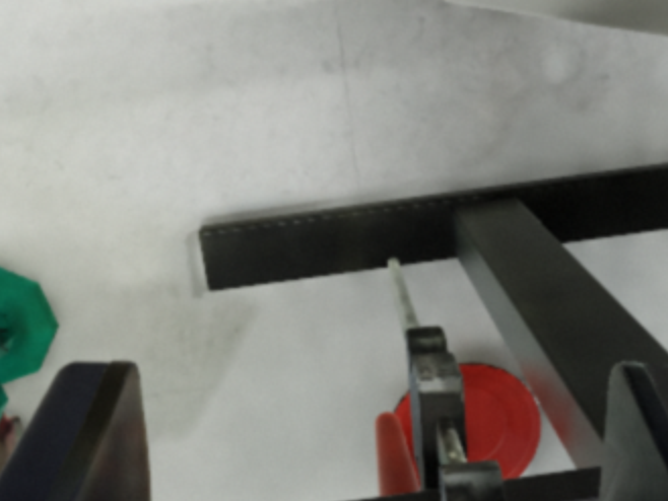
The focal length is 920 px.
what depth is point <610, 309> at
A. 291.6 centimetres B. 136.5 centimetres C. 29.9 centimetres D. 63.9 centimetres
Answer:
D.
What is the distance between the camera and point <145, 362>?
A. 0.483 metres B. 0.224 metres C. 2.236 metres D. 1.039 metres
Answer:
D.
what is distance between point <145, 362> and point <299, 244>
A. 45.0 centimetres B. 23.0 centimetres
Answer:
B.
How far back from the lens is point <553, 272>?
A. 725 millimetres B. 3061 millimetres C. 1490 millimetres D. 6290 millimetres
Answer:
A.
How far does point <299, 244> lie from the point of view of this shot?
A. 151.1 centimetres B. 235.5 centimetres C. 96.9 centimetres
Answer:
C.
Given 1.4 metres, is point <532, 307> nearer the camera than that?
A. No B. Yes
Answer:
B.
